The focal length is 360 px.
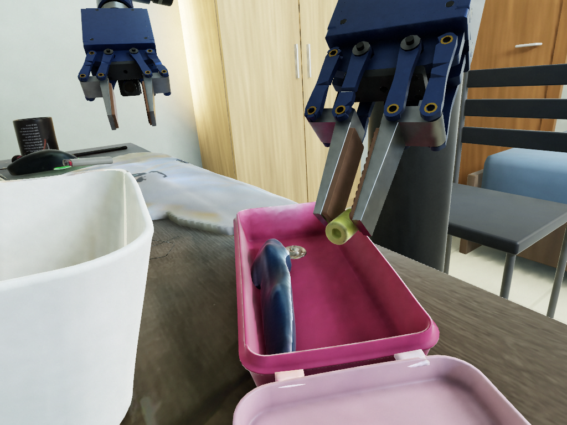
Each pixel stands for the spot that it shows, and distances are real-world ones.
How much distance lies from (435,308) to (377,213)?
0.247 ft

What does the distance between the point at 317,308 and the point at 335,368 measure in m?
0.061

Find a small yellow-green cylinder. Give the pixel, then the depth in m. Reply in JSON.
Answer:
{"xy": [335, 234], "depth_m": 0.185}

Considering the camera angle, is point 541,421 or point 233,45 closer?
point 541,421

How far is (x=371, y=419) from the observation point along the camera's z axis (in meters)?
0.124

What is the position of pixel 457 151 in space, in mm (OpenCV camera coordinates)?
(678, -239, 1387)

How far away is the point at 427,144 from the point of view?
7.59 inches

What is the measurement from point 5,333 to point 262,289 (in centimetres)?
14.3

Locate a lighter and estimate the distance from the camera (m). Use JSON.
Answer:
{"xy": [71, 161], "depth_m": 0.639}

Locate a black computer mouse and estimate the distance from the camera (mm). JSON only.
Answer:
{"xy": [48, 160], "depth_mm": 686}

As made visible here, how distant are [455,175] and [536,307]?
0.605 metres

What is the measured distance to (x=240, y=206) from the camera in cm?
39.9

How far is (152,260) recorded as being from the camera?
0.298m

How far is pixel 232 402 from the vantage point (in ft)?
0.524

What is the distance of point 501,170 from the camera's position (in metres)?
1.590

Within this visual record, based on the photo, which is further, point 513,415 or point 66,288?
point 513,415

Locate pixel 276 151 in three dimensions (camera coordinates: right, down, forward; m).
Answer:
(-0.041, -0.362, 2.104)

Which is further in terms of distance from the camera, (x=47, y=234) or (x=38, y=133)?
(x=38, y=133)

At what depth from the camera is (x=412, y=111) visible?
18.2cm

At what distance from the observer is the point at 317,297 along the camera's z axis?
21.9cm
